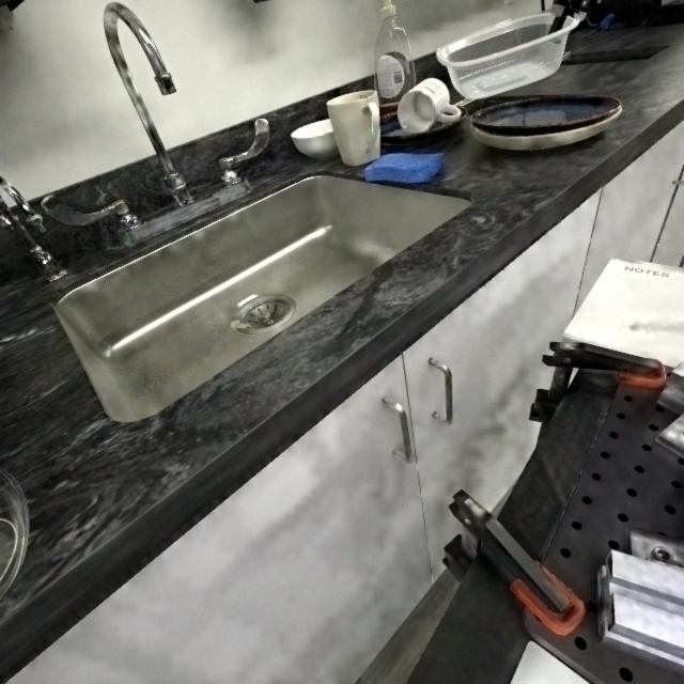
Prompt: The clear plastic container located at (484,70) further away than the white mug located at (420,118)?
Response: No

Prompt: Please give distance of the cream mug located at (361,133) from the spot at pixel (329,19). Roughly is fine.
Response: Approximately 35 centimetres

Prompt: Who's farther from the camera here, the spot at pixel (233,461) or the cream mug located at (361,133)?
Response: The cream mug located at (361,133)

Prompt: What's the distance from my viewpoint to the dark blue plate located at (585,108)? Roughly is fine.
Response: Approximately 66 centimetres

Prompt: Compute the depth of the blue sponge located at (390,170) in camera coordinates. Roughly is fine.
Response: Approximately 65 centimetres

